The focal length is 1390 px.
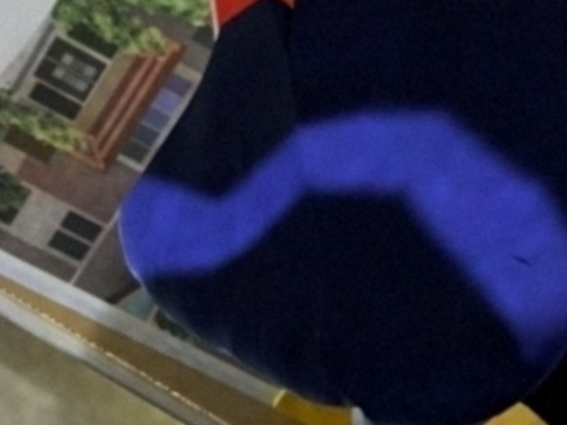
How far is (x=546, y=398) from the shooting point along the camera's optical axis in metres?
0.150

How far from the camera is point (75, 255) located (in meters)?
0.397

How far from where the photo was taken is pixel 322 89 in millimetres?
143

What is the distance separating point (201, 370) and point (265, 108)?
10.99 inches

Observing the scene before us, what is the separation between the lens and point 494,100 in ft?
0.425

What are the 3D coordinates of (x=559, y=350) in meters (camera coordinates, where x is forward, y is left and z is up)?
(0.120, -0.024, -0.012)

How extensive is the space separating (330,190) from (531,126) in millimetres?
22

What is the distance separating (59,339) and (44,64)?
3.60 inches

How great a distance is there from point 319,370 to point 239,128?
0.108 feet

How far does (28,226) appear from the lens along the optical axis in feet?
1.286

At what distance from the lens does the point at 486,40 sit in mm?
133

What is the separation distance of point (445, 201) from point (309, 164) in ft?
0.056

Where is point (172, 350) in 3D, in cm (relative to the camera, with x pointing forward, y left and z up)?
(41.6, 3.3, -4.1)

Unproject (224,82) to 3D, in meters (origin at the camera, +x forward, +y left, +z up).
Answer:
(0.156, 0.007, 0.015)

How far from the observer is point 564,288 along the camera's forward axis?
0.118 meters

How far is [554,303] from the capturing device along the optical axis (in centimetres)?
11.8

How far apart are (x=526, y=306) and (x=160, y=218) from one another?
5.8 cm

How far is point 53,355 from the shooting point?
1.966ft
